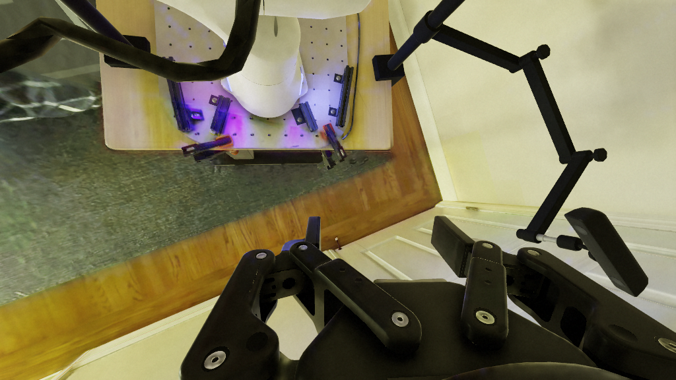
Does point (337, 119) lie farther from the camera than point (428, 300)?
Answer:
Yes.
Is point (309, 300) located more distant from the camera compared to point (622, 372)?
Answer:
Yes.
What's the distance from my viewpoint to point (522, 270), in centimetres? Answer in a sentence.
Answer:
The distance from the camera to point (522, 270) comes out to 11.0 cm.
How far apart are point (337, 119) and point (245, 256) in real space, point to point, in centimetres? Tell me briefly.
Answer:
distance from point (337, 119) to point (245, 256) is roughly 53.1 cm
